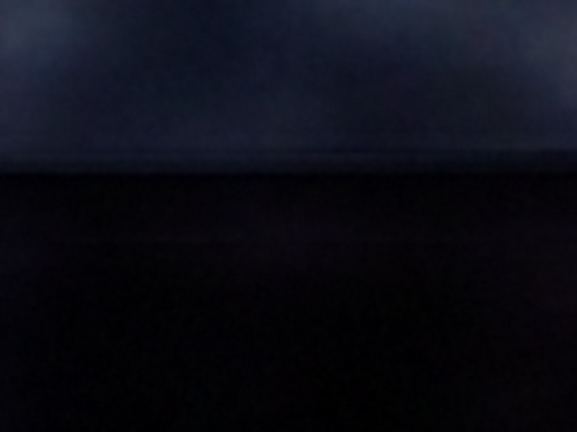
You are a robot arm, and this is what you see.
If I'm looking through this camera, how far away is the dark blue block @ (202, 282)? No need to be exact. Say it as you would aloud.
Ten centimetres.

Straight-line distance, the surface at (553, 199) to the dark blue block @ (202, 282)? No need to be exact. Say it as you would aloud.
Two centimetres.

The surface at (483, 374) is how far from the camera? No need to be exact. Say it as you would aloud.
Ten centimetres.

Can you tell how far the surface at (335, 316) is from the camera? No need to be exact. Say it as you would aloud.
Ten centimetres.

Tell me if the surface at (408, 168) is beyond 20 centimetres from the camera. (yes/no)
No.

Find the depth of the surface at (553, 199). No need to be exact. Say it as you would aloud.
Ten centimetres.

